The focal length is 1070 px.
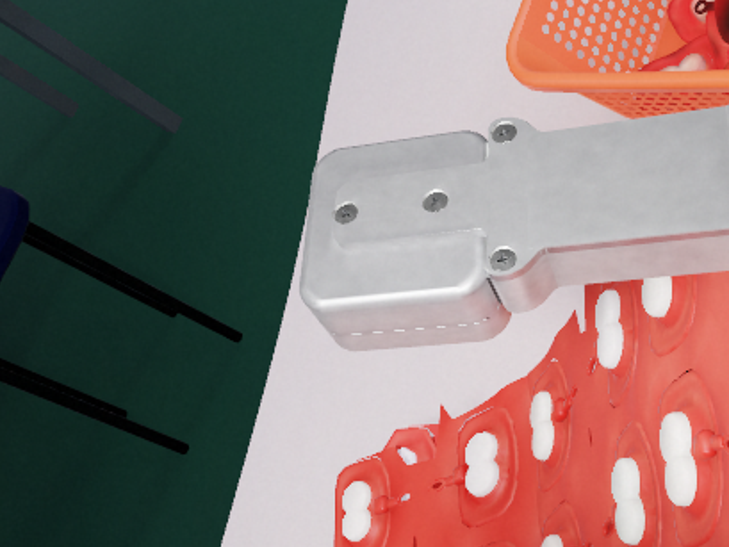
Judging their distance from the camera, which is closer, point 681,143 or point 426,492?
point 681,143

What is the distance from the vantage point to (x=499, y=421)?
46.5 cm

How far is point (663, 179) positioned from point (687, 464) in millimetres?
126

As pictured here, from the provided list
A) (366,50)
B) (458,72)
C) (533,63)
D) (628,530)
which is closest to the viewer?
(628,530)

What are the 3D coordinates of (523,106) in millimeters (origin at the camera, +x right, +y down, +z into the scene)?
(98, -103, 658)

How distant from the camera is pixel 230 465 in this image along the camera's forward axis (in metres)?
1.914

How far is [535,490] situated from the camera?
17.23 inches

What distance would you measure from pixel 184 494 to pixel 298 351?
134.5cm

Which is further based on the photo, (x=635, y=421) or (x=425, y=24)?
(x=425, y=24)

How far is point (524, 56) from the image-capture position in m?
0.555

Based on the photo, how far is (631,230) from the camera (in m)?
0.206

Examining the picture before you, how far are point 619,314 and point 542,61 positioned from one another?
8.97 inches

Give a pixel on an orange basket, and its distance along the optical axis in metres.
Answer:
[530,40], 0.559 metres

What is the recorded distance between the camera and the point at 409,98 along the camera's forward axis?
2.399 feet

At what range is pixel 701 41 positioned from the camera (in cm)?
57.7

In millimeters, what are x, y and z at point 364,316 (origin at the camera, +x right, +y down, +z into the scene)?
(0, 9, 227)

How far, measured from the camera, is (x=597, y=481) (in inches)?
15.13

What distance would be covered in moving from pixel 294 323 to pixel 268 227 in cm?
143.9
